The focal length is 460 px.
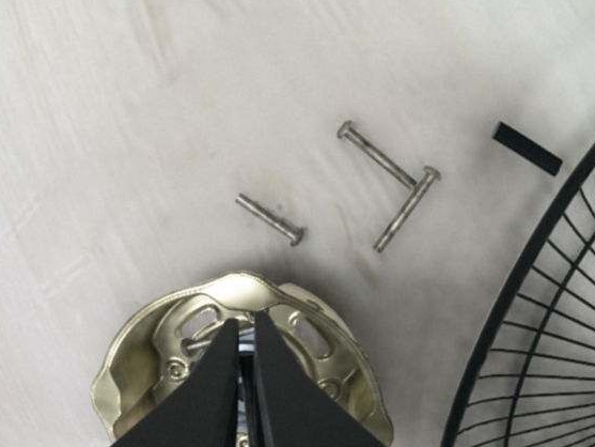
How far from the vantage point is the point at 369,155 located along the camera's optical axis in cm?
15.4

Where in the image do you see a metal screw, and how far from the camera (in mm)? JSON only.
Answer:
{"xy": [390, 165], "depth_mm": 153}

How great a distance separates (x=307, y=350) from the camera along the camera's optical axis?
0.165 metres

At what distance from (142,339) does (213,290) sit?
0.166 feet

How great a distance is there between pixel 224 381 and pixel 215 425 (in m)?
0.014

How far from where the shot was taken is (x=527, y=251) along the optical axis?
122mm

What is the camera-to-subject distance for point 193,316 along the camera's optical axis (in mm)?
165

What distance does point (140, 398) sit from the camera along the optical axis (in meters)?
0.162

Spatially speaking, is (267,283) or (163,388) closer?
(267,283)

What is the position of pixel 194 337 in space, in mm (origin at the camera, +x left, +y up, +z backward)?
(38, -43, -166)

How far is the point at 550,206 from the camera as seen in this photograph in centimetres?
12.1

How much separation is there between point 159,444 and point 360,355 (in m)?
0.084

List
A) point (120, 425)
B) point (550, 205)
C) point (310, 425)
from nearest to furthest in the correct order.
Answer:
point (310, 425) < point (550, 205) < point (120, 425)

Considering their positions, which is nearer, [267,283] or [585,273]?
[267,283]

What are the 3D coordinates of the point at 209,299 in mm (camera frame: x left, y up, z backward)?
(32, -28, -165)

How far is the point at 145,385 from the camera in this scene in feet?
0.520

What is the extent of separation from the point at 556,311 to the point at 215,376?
5.36 inches

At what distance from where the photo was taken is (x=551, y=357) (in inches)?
6.17
